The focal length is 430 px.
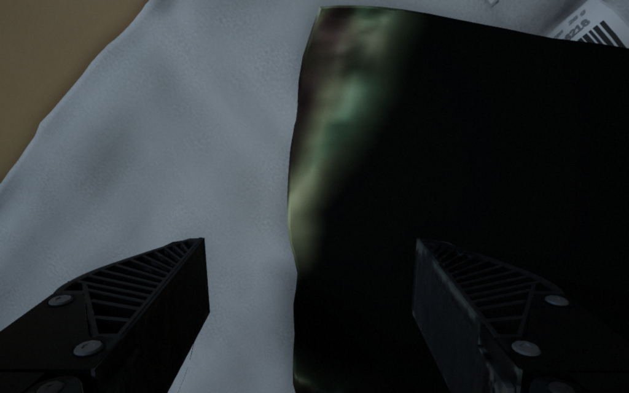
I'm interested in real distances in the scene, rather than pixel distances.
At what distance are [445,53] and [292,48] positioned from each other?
5.3 cm

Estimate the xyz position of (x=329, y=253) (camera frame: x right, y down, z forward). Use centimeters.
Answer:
(0.6, 2.1, 16.2)

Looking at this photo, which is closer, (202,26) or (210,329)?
(202,26)

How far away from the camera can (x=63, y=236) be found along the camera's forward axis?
0.564 feet

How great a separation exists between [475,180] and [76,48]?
0.15 meters

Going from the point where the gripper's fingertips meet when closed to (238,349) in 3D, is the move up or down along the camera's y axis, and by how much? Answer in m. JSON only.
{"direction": "down", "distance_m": 0.040}

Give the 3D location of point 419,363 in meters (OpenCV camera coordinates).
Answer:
(0.042, 0.067, 0.173)

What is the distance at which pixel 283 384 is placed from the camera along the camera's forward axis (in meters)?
0.19

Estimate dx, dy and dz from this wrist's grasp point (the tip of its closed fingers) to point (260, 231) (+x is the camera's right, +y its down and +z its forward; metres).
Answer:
(-0.020, -0.010, 0.023)

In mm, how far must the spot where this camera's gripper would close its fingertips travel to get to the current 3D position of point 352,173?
37

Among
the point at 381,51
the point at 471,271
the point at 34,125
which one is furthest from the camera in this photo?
the point at 34,125

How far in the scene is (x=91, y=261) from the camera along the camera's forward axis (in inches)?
6.83

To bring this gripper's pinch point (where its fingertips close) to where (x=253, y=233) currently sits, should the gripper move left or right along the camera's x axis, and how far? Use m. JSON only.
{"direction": "left", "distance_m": 0.023}

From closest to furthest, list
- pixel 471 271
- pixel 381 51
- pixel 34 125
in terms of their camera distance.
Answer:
pixel 471 271 < pixel 381 51 < pixel 34 125

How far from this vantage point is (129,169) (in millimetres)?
165

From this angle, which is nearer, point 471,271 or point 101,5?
point 471,271

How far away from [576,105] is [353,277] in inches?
3.90

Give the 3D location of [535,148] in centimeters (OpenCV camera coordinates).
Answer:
(7.8, -1.7, 15.2)

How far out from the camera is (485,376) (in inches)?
3.12

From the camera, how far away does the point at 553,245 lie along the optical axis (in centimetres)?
16.0

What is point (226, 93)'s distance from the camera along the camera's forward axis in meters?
0.16

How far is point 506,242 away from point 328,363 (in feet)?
0.28

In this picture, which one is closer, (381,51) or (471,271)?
(471,271)

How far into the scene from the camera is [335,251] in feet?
0.53

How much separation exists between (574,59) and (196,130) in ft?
0.44

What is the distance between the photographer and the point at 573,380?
2.67 inches

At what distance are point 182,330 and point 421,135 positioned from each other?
100 millimetres
